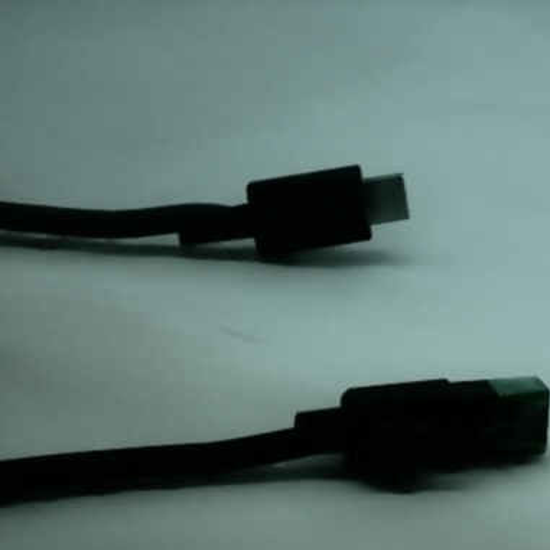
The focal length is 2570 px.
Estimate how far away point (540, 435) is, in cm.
42.6
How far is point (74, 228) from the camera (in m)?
0.49
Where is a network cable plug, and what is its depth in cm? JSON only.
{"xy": [464, 432], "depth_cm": 41.4}
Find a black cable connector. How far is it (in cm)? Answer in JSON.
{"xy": [295, 202], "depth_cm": 49.2}
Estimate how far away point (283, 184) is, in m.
0.49
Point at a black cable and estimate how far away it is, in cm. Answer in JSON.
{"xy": [247, 448], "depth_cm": 41.2}
